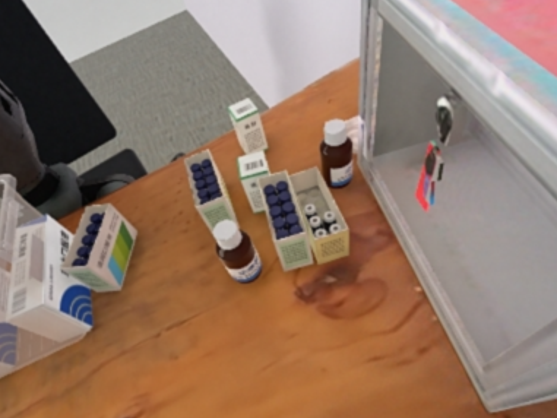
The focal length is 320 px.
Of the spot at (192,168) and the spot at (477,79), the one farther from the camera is the spot at (192,168).
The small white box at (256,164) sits 0.426 metres from the camera.
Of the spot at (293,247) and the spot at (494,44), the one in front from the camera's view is the spot at (494,44).
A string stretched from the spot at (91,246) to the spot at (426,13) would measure 0.430 metres.
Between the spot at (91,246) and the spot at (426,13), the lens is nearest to the spot at (426,13).
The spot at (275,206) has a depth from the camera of 0.397 metres.
